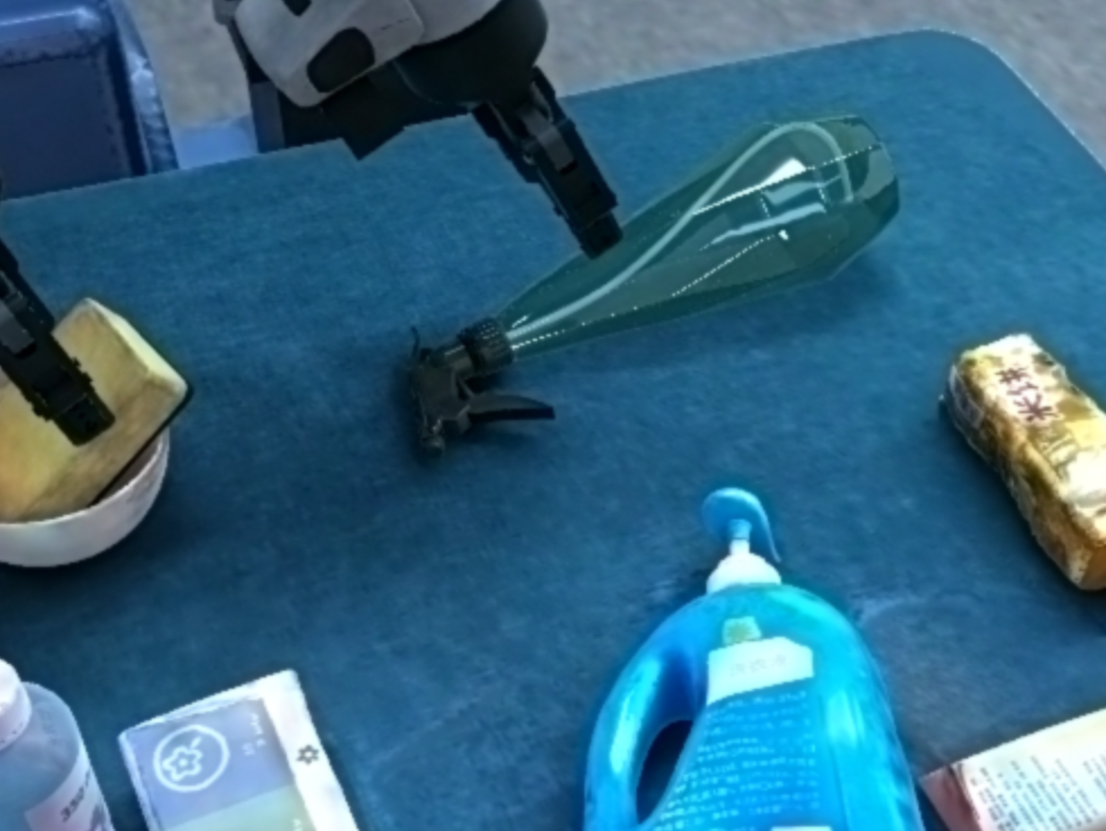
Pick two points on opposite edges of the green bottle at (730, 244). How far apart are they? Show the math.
Physical span ≈ 19.8 cm
Endpoints: (599, 338), (880, 139)
Span in the image = √((880 - 599)² + (338 - 139)²) = 344 px
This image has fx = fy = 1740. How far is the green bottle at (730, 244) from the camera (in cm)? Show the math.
Distance from the camera = focal length · physical span / span in the image = 1740 · 19.8 / 344 = 100.2 cm
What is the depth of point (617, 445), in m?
0.94
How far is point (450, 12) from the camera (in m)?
0.75
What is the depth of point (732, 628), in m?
0.78
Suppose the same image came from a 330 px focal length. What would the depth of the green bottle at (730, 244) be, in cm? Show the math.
Distance from the camera = focal length · physical span / span in the image = 330 · 19.8 / 344 = 19.0 cm
